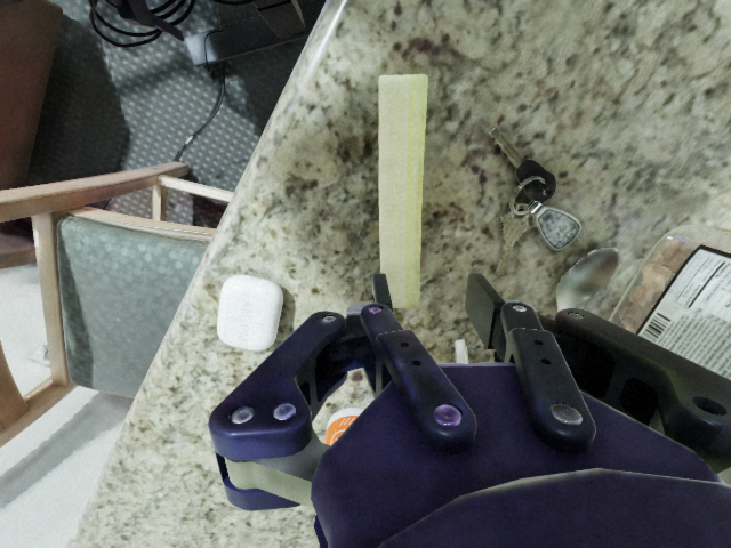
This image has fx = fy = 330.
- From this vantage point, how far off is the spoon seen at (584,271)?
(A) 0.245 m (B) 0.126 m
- A
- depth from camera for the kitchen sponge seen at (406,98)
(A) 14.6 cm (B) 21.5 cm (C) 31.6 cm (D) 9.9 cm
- A
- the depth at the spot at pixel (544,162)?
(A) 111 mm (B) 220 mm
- B
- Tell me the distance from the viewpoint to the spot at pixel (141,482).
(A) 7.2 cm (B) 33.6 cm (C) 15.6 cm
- B
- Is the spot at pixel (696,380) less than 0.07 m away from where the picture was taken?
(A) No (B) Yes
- A
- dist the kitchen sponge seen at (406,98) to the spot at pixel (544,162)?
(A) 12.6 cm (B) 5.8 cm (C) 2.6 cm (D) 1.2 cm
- A
